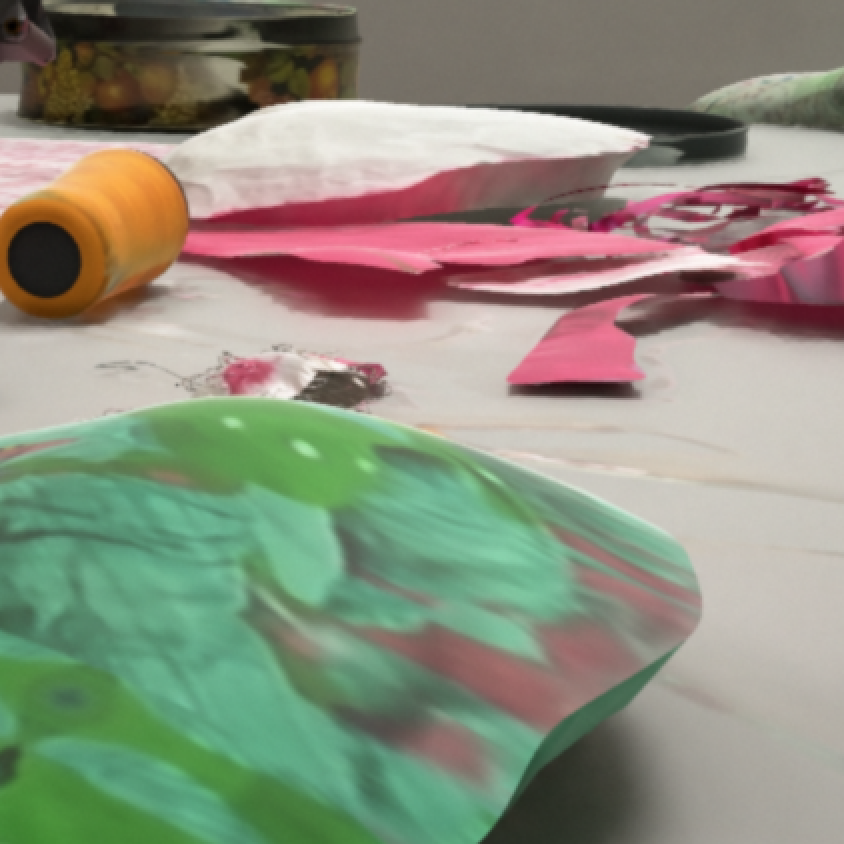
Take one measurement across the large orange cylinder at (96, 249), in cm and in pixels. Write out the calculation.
Real span ~ 4.4 cm
Edge pixels: (59, 176), (118, 293)
Apparent span = sqrt((118 - 59)**2 + (293 - 176)**2) = 131 px
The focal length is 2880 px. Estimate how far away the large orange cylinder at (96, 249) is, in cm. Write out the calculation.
Depth = focal length * real span / apparent span = 2880 * 4.4 / 131 = 96.7 cm
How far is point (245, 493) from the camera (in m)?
0.509
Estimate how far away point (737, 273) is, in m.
1.016
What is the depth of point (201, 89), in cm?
154.1
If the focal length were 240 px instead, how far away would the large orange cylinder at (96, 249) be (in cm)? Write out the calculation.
Depth = focal length * real span / apparent span = 240 * 4.4 / 131 = 8.1 cm
